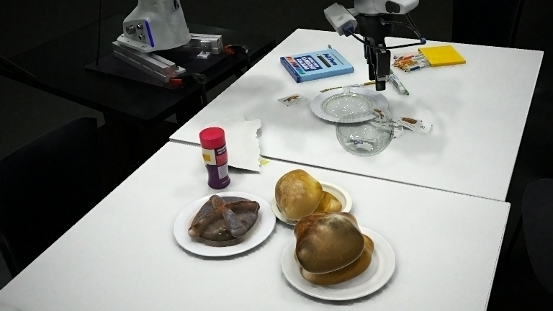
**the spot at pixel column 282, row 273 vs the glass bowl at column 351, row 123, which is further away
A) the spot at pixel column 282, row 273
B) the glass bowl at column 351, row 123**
B

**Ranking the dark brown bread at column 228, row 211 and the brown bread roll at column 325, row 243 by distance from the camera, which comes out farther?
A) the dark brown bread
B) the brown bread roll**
A

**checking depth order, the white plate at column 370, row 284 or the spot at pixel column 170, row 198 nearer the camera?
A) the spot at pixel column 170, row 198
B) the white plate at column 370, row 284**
B

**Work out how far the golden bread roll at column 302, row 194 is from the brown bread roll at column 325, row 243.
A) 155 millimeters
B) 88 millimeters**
A

